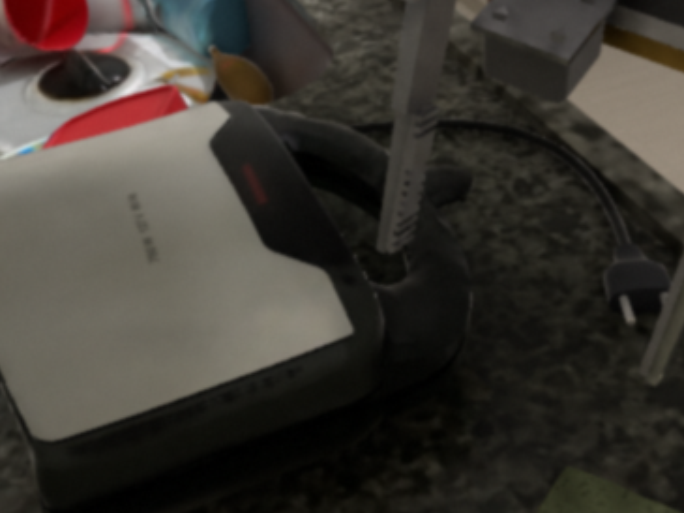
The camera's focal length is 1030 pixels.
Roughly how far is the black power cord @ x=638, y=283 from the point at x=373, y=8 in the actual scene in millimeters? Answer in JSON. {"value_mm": 373}
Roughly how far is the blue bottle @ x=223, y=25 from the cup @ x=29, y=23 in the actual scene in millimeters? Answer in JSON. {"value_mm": 210}
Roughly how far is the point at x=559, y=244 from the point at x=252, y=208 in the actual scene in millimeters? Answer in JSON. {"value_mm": 173}
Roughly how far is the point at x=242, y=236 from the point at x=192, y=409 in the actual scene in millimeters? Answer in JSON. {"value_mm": 86}
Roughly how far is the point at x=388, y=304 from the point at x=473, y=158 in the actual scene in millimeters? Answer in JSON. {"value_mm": 202}
